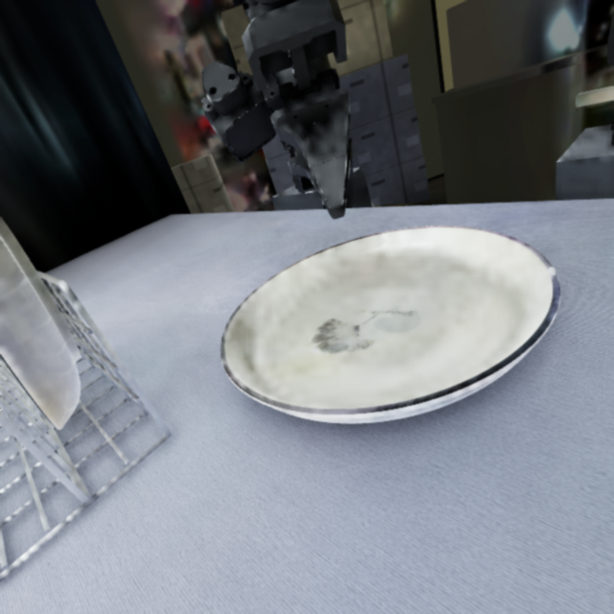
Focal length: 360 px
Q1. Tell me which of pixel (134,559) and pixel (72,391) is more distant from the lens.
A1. Pixel (72,391)

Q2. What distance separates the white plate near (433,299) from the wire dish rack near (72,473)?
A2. 223 millimetres

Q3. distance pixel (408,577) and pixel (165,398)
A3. 173 millimetres

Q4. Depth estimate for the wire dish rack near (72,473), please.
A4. 187 millimetres

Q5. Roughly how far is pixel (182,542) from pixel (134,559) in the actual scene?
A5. 20 millimetres

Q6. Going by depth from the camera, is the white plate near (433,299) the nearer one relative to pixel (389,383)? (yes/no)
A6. No

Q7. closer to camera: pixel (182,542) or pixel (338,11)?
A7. Pixel (182,542)

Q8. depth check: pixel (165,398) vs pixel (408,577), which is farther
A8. Pixel (165,398)

